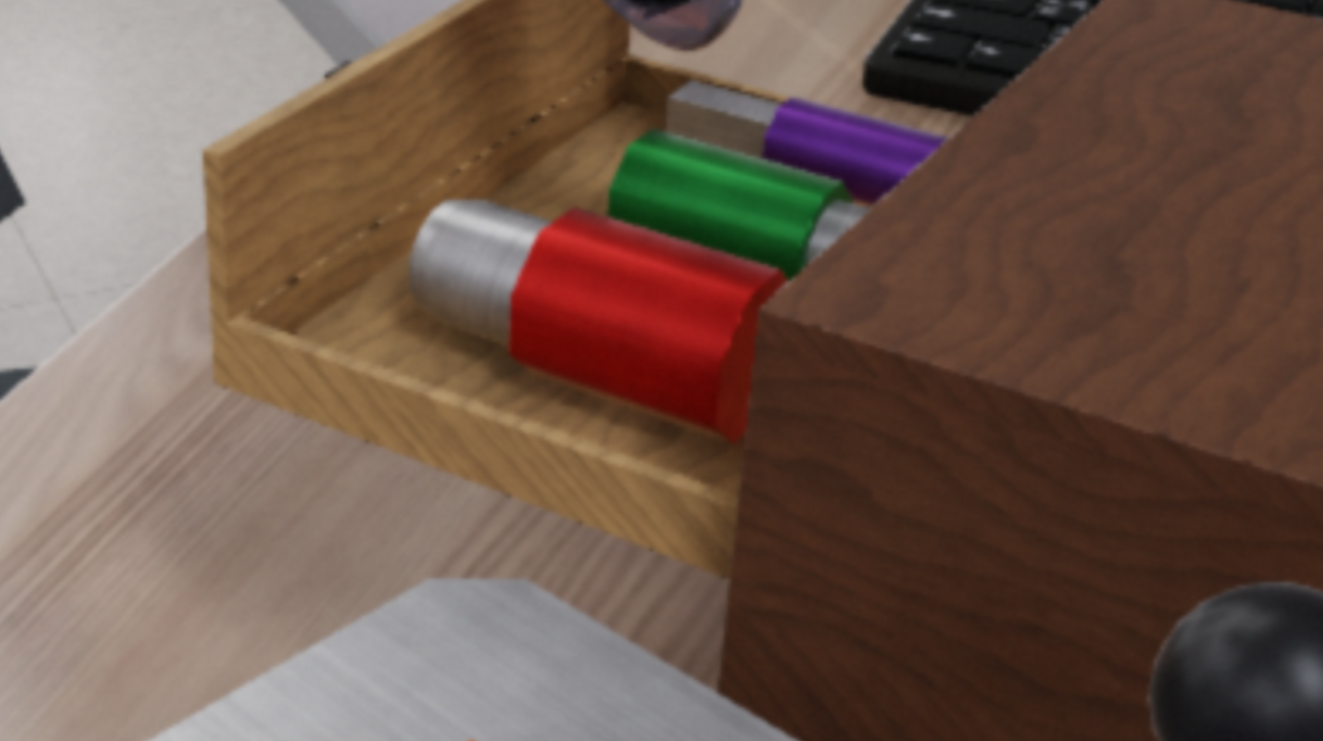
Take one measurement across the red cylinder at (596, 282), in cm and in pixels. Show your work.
True span ≈ 2.9 cm
Edge pixels: (565, 384), (616, 220)
Span in pixels = √((616 − 565)² + (384 − 220)²) = 172 px
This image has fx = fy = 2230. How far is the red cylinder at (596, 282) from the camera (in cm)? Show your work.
Depth = focal length × true span ÷ span in pixels = 2230 × 2.9 ÷ 172 = 37.6 cm
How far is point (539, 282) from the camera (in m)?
0.37
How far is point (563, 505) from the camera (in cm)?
36.2
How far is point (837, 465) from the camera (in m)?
0.32
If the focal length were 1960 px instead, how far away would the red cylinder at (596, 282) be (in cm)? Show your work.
Depth = focal length × true span ÷ span in pixels = 1960 × 2.9 ÷ 172 = 33.0 cm
